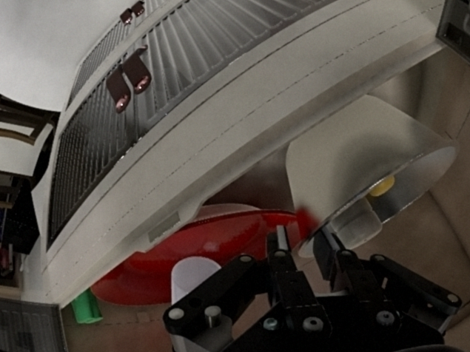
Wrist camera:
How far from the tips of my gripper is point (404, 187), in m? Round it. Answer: About 0.13 m.
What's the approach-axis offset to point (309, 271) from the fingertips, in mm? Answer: About 155 mm.
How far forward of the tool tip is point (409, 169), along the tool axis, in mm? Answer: About 48 mm.
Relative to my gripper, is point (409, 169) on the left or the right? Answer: Right.
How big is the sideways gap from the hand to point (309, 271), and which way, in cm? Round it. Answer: 5 cm to the right.
